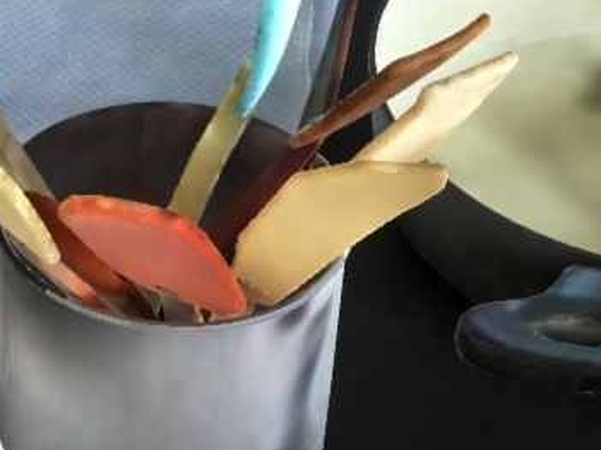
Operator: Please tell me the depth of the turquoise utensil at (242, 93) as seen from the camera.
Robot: About 1.29m
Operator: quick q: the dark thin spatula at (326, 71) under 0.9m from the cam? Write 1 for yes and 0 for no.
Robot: 0
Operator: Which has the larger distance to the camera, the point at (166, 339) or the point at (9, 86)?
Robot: The point at (9, 86)
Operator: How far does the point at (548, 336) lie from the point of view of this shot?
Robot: About 1.35m
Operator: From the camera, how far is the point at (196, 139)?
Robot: About 1.31m
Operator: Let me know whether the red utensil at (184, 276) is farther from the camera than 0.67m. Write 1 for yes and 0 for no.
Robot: 1
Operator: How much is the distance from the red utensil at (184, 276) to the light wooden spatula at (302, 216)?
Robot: About 0.05m
